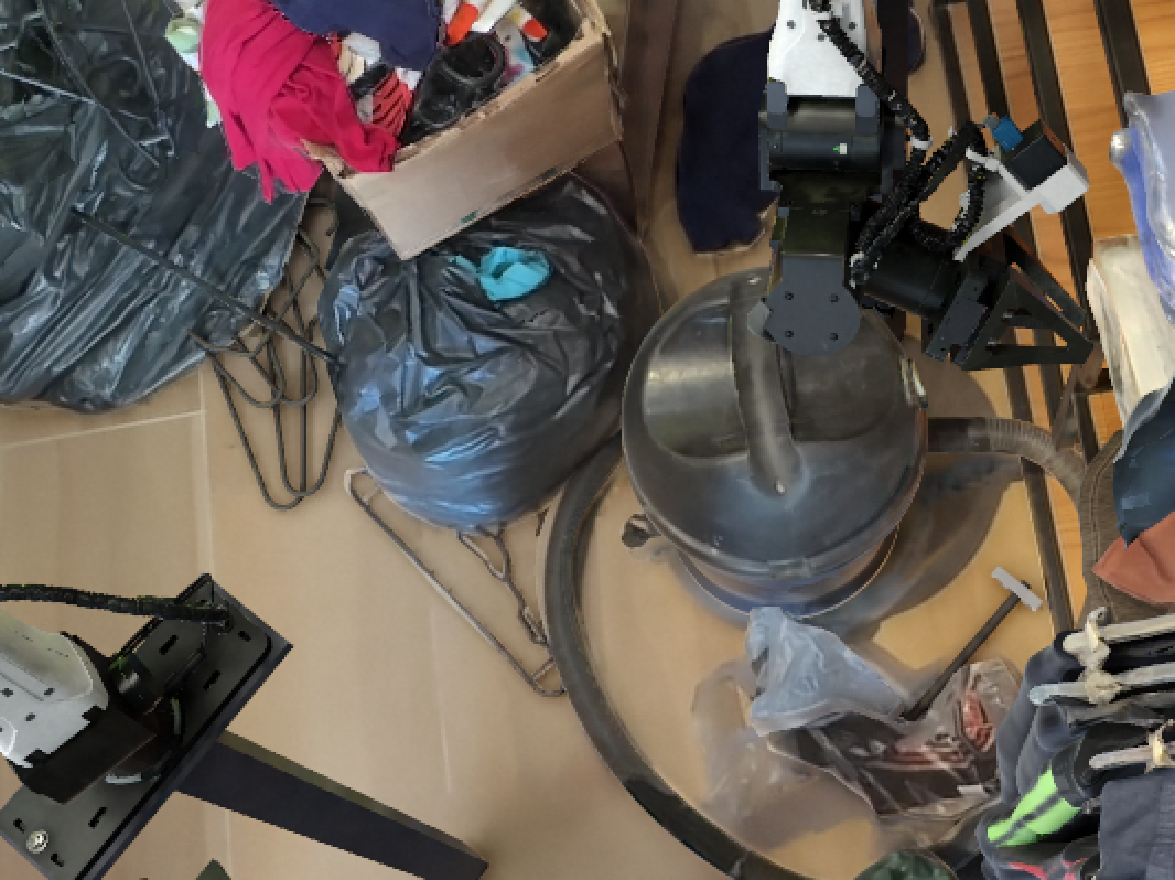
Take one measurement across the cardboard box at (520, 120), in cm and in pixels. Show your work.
True size ≈ 30.6 cm
Edge pixels: (370, 223), (616, 55)
Apparent size = √((616 − 370)² + (223 − 55)²) = 298 px
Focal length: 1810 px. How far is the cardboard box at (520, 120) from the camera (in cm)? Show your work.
Distance from the camera = focal length × true size / apparent size = 1810 × 30.6 / 298 = 185.9 cm
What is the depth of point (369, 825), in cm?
162.0
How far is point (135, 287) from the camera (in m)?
2.210
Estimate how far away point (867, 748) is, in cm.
202.6
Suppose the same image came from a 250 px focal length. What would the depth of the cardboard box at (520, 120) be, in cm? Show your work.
Distance from the camera = focal length × true size / apparent size = 250 × 30.6 / 298 = 25.7 cm
